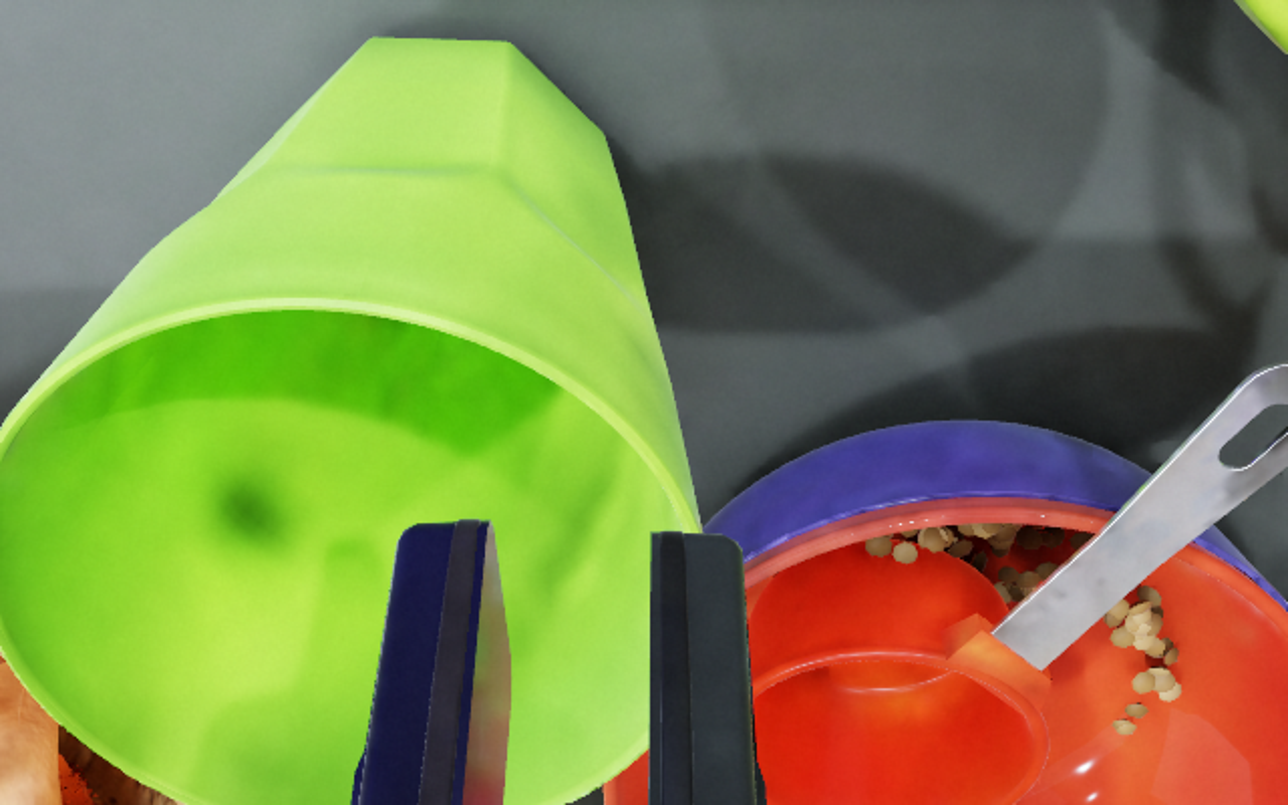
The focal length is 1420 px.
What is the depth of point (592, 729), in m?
0.189
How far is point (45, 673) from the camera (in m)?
0.175
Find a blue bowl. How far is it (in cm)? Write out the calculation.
Location: (1015, 459)
Opposite edges: (722, 507), (1114, 454)
Apparent size = √((1114 - 722)² + (507 - 454)²) = 396 px
Actual size ≈ 7.4 cm
Depth = focal length × actual size / apparent size = 1420 × 7.4 / 396 = 26.5 cm
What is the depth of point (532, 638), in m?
0.209
